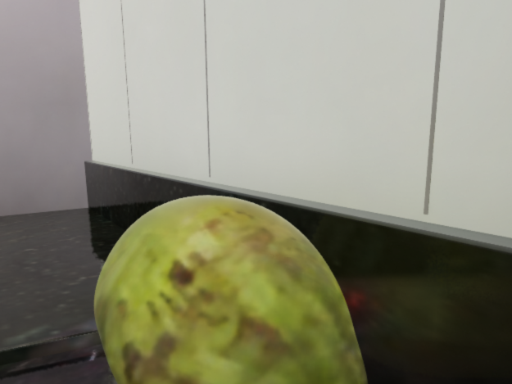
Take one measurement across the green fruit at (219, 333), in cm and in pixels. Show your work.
Physical span ~ 14.5 cm
Edge pixels: (109, 365), (344, 298)
Span in pixels = sqrt((344 - 109)**2 + (365 - 298)**2) = 244 px
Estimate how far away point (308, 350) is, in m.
0.236
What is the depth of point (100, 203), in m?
1.045
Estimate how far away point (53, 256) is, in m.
0.717
